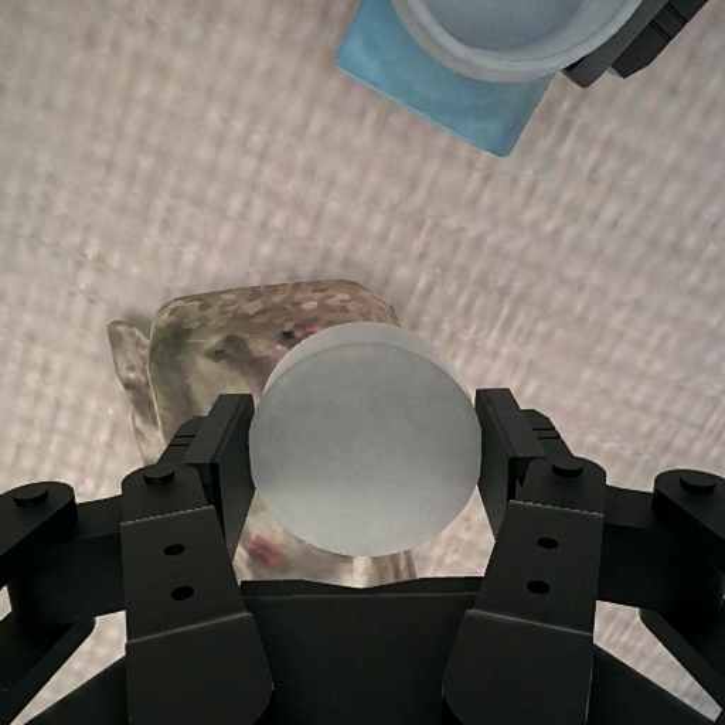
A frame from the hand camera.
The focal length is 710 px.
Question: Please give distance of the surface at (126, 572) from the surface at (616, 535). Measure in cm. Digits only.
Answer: 7.1

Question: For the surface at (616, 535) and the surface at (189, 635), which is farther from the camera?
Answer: surface at (616, 535)

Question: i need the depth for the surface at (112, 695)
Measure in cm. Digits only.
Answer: 7.1

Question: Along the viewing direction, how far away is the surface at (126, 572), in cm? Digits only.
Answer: 8.1

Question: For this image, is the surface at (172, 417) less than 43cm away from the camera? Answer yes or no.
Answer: yes

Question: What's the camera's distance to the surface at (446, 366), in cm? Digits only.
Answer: 15.1

